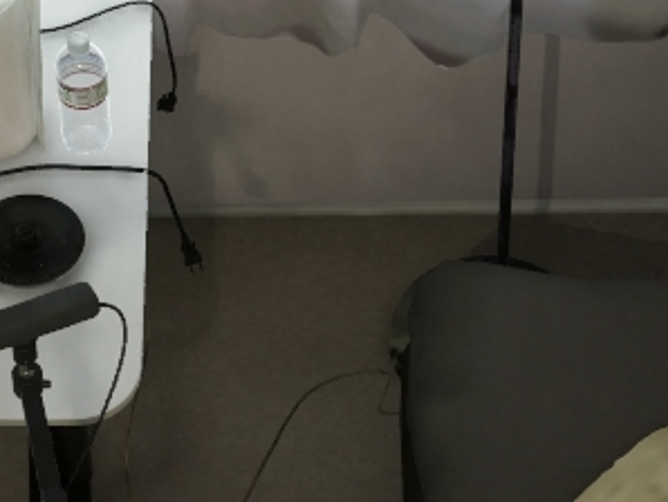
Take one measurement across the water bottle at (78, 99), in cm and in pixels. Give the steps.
Actual size ≈ 6.1 cm
Edge pixels: (58, 101), (107, 97)
Size in pixels = sqrt((107 - 58)^2 + (101 - 97)^2) = 49 px
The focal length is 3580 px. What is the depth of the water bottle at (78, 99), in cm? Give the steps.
Depth = focal length * actual size / size in pixels = 3580 * 6.1 / 49 = 445.7 cm
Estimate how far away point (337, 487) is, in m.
5.10
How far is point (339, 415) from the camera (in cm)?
518.2
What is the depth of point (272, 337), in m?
5.28
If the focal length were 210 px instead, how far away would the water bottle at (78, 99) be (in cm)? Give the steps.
Depth = focal length * actual size / size in pixels = 210 * 6.1 / 49 = 26.1 cm
